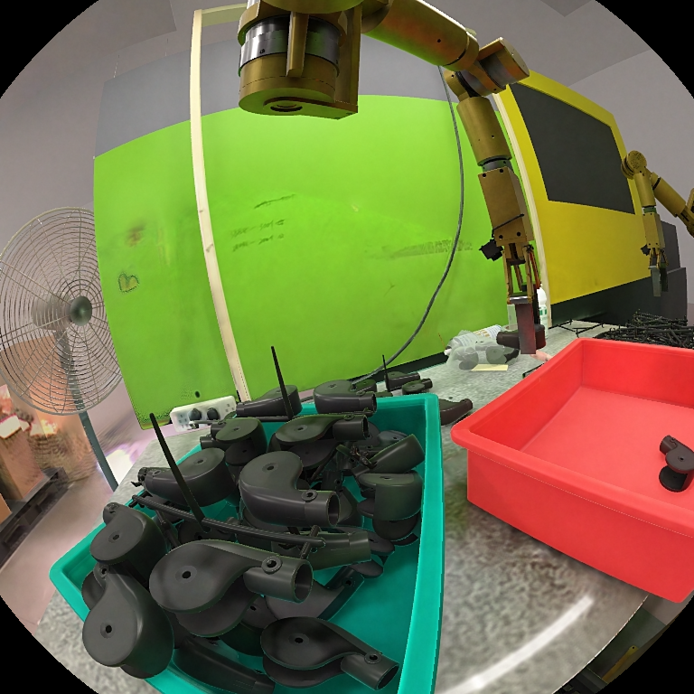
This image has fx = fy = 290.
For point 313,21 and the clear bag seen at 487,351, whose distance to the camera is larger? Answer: the clear bag seen at 487,351
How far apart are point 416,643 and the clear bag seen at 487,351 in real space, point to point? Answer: 57.2 centimeters
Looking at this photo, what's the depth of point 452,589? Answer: 15.6 centimeters
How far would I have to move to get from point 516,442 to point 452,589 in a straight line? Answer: 18.3 centimeters
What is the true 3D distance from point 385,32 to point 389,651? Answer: 48.6 centimeters
